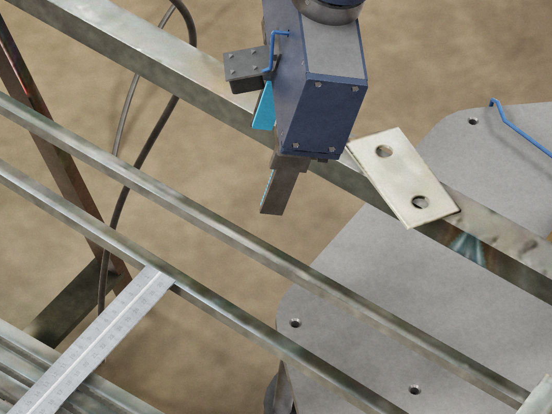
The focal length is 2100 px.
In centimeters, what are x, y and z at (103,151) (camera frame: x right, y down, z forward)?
(-13.1, -4.2, 158.9)

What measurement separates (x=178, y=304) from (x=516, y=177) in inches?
21.52

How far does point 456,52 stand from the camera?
2.988 m

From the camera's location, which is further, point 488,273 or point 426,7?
point 426,7

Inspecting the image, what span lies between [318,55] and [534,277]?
0.318 meters

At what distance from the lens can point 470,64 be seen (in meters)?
2.973

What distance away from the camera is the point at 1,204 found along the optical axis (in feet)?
8.905

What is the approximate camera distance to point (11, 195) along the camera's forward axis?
2.726m

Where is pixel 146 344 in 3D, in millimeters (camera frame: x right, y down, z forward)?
(-159, 169, 2582)

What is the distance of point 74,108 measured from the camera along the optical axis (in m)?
2.842

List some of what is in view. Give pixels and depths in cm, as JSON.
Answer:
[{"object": "dark grey cable", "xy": [189, 24], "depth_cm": 193.2}, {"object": "off-white metal plate", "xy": [388, 176], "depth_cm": 166.0}, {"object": "combination square", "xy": [72, 363], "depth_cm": 144.2}]

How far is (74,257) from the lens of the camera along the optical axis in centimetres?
266.5

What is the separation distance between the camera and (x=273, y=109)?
157.0cm

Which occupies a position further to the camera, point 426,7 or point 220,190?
point 426,7

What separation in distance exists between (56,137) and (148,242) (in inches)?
43.45

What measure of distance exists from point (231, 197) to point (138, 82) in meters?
0.243

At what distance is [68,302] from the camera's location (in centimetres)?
246.7
